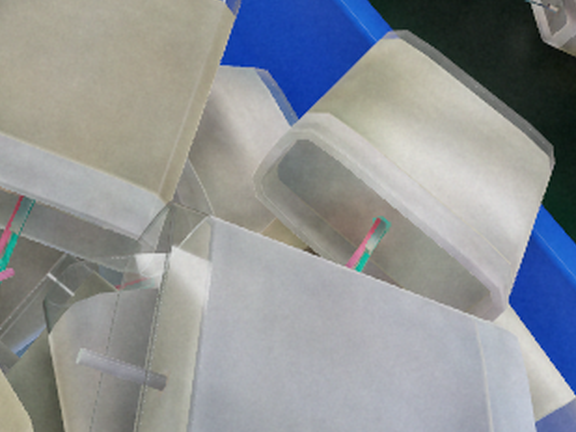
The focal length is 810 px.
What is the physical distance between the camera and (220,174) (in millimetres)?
148

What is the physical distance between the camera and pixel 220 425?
0.08 metres

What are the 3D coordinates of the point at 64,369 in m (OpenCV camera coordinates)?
(-0.030, 0.020, 0.106)

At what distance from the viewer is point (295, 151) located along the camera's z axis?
5.13 inches

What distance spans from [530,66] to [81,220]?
0.30 m

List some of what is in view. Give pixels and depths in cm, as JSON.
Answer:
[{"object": "white charger shell", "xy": [358, 181], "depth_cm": 12.8}]

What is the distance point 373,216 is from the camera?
13.1cm

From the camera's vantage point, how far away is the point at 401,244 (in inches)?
5.16

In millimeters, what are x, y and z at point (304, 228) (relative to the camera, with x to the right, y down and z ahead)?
(2, 2, 131)

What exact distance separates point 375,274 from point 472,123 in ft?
0.12

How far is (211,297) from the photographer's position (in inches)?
3.55

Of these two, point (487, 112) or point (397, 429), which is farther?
point (487, 112)

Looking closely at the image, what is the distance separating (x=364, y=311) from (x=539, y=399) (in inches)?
2.08

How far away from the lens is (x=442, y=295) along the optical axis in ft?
0.43

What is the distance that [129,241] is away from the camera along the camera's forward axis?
0.13 meters

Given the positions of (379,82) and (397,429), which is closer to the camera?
(397,429)

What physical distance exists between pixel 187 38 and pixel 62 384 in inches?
2.25
